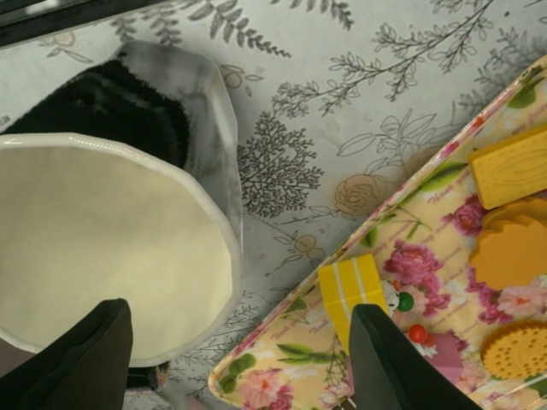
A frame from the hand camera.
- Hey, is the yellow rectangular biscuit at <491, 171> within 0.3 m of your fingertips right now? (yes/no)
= yes
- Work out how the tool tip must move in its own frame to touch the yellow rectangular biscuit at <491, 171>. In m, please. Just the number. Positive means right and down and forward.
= (0.115, -0.026, 0.124)
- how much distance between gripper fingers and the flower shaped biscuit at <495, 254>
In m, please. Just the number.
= 0.172
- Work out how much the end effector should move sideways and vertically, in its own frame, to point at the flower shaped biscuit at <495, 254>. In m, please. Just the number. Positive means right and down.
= (0.121, 0.016)
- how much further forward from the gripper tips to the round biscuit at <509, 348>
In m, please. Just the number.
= 0.173
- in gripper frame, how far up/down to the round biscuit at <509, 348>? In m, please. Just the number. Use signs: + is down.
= 0.099
